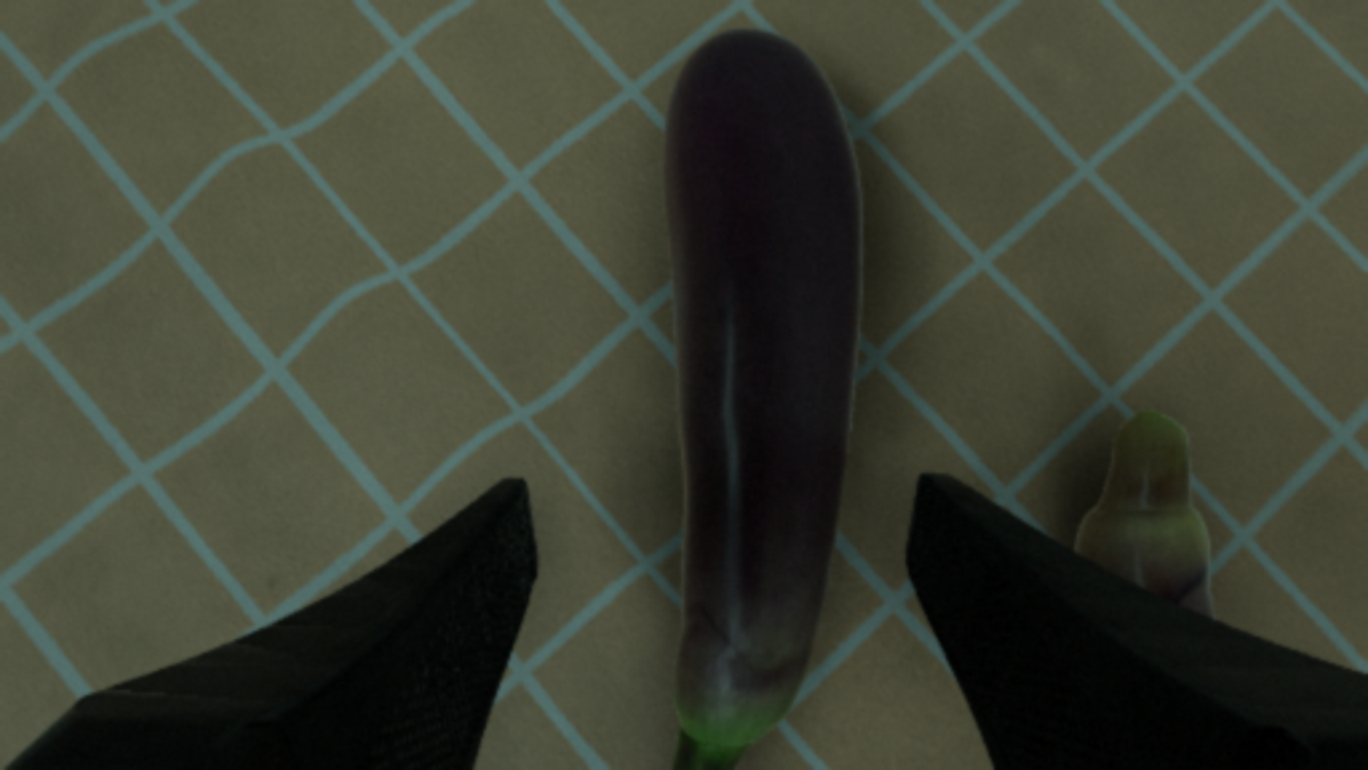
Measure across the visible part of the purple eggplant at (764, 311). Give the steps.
True span ≈ 14.1 cm
Edge pixels: (759, 29), (772, 726)
Span in pixels = √((772 - 759)² + (726 - 29)²) = 697 px
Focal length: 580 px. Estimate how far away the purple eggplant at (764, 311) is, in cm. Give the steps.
Depth = focal length × true span / span in pixels = 580 × 14.1 / 697 = 11.7 cm
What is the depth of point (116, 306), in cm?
14.6
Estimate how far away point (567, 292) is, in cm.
15.0
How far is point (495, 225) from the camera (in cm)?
15.1
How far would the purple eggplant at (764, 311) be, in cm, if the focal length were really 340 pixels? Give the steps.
Depth = focal length × true span / span in pixels = 340 × 14.1 / 697 = 6.9 cm
